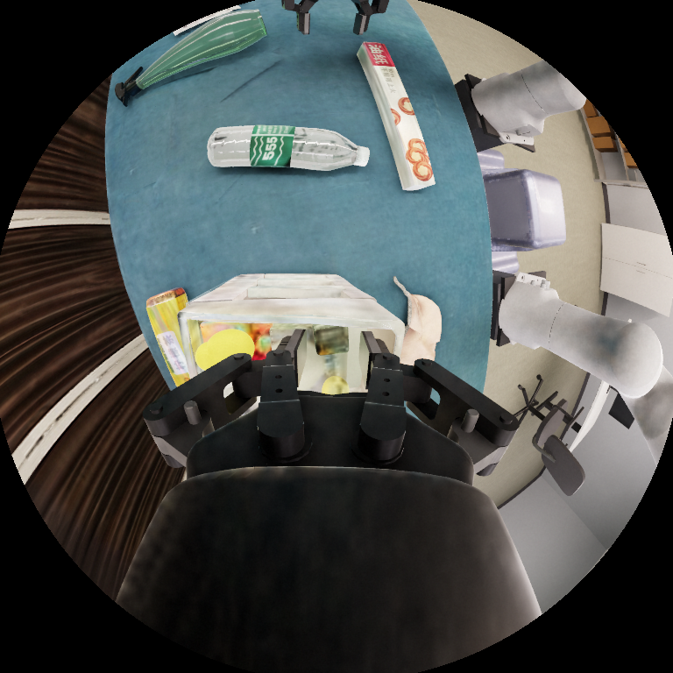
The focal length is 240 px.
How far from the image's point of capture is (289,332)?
0.552 feet

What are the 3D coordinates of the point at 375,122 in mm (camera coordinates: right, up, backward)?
(64, 353, -277)

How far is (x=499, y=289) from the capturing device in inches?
17.50

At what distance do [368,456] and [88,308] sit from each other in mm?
747

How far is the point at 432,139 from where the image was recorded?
0.302 metres

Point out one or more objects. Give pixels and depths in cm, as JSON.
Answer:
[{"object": "clear water bottle", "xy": [281, 149], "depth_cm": 22.9}]

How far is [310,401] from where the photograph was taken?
7.9cm

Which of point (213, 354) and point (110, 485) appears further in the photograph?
point (110, 485)

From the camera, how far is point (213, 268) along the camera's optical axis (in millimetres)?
317

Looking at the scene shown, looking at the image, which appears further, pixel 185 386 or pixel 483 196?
pixel 483 196

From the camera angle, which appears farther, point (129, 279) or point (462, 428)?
point (129, 279)

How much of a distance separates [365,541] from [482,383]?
64.9 centimetres

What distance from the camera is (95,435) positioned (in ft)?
1.022

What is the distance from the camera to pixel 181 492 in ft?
0.076

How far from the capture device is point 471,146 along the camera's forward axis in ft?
1.031

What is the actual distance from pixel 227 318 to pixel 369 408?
0.378 ft

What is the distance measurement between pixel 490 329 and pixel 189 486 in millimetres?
589

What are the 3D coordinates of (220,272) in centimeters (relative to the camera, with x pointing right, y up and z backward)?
(-17.5, 9.7, -32.2)
